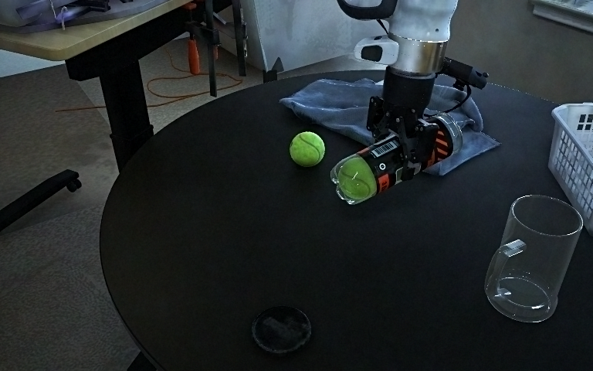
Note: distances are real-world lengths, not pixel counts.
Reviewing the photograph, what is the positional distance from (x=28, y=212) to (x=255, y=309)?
175.0 centimetres

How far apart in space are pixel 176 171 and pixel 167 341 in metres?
0.41

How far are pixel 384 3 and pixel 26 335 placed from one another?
4.934 feet

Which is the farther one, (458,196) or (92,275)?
(92,275)

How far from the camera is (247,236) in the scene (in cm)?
88.7

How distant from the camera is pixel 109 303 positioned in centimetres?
178.2

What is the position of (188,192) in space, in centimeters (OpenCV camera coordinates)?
(-19.5, 1.3, 98.9)

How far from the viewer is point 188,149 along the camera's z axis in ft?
3.65

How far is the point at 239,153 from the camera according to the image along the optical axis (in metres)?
1.10

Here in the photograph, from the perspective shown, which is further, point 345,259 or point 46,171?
point 46,171

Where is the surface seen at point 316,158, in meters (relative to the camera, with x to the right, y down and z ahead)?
(0.038, -0.051, 1.021)

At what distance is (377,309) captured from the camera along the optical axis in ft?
2.48

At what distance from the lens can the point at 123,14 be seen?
102.5 cm

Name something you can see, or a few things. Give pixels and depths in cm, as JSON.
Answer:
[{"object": "black lid", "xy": [281, 337], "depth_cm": 71.2}, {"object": "clear mug", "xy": [518, 259], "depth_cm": 69.2}, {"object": "tennis ball can", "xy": [377, 175], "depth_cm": 84.0}]

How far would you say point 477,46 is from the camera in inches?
69.31

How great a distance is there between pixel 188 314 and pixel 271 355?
136 millimetres

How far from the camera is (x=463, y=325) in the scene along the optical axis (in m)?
0.73

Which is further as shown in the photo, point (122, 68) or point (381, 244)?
point (122, 68)
